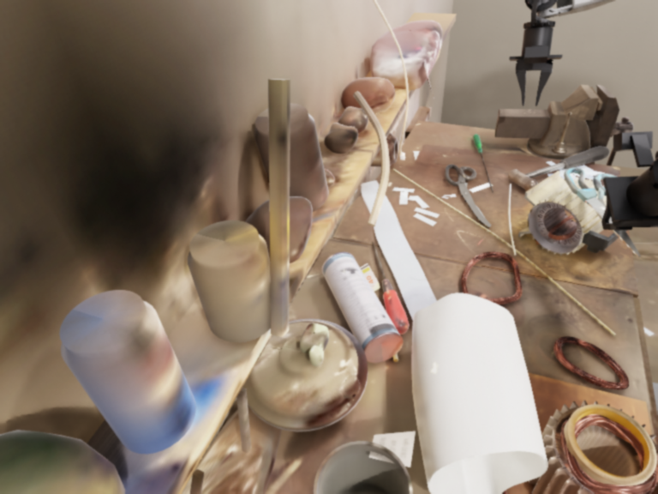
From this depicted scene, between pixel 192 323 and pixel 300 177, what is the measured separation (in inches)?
9.18

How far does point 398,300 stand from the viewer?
804 millimetres

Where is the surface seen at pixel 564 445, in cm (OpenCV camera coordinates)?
(25.9, 21.9, 50.7)

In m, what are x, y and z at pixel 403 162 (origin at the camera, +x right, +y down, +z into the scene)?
(0.198, -0.223, 1.214)

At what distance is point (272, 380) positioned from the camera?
644 millimetres

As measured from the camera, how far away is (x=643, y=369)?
27.83 inches

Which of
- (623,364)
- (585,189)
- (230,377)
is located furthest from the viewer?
(585,189)

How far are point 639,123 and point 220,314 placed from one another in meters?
2.738

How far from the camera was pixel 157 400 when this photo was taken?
36.5cm

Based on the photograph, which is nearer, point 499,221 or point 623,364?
point 623,364

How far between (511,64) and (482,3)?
1.162ft

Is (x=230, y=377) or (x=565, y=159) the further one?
(x=565, y=159)

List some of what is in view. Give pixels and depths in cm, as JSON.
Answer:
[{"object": "white sheet roll", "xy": [474, 351], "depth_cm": 59.5}, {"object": "jar", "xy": [220, 285], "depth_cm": 43.4}, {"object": "spray can", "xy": [352, 287], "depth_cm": 77.8}, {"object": "finned stator housing", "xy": [545, 230], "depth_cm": 91.9}]

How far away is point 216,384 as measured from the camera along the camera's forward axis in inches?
17.93

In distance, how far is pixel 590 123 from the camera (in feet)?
3.795

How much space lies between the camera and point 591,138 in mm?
1180

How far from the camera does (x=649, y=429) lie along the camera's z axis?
617 millimetres

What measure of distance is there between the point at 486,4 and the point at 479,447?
2.457m
